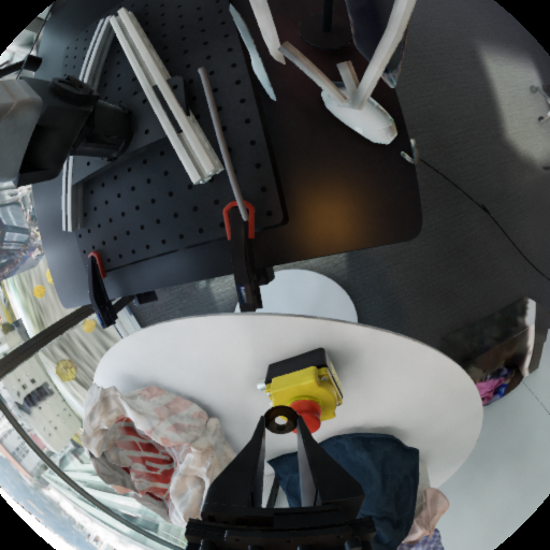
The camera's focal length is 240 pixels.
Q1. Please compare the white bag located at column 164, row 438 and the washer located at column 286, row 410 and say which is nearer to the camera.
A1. washer

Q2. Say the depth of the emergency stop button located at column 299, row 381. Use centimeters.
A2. 24.1

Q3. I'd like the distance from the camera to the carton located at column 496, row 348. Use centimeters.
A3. 84.1

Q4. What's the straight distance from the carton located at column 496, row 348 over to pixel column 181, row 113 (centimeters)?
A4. 150.4

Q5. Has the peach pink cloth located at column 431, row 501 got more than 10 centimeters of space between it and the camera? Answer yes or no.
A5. yes

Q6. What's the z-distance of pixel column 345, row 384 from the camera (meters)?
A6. 0.302

